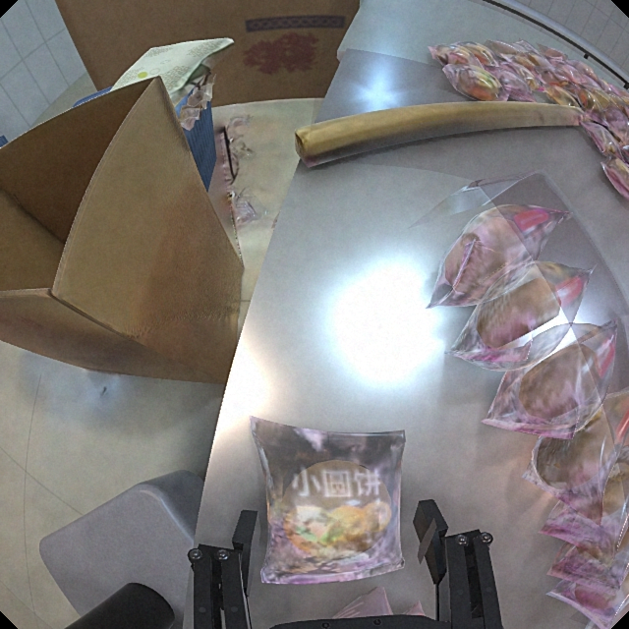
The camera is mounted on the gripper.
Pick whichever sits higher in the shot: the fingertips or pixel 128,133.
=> pixel 128,133
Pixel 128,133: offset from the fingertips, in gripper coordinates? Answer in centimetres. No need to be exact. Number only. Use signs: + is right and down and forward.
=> [-23, -27, 20]
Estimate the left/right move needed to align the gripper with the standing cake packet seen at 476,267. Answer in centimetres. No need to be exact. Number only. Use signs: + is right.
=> 6
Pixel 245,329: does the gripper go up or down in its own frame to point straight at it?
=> up
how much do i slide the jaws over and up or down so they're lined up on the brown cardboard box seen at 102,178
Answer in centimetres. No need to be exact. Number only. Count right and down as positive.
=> [-23, -21]
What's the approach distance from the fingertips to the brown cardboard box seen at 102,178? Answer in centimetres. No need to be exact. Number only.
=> 16
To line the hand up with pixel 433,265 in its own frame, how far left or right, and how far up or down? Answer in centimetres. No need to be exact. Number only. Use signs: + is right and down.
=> [7, -11]
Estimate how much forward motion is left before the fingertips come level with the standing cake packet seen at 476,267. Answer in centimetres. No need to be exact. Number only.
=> 3
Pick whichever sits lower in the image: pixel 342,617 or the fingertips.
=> pixel 342,617
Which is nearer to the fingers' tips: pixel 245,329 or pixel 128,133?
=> pixel 245,329
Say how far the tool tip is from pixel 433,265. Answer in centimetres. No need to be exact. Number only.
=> 16
